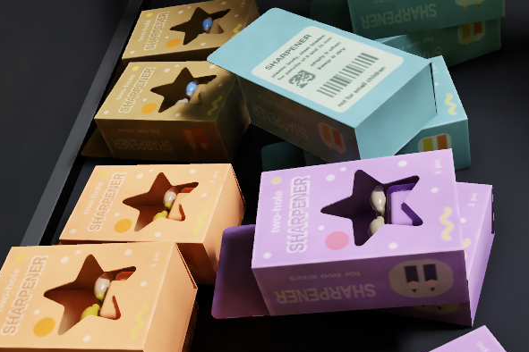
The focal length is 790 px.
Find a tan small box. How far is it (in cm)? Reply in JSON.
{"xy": [163, 122], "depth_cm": 42.2}
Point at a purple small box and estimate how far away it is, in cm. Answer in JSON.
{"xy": [264, 265], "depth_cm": 29.0}
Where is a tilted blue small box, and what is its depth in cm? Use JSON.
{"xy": [367, 103], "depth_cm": 33.5}
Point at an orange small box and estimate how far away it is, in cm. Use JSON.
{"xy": [120, 310], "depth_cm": 29.4}
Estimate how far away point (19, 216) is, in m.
0.435
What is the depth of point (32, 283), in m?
0.318
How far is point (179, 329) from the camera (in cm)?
31.4
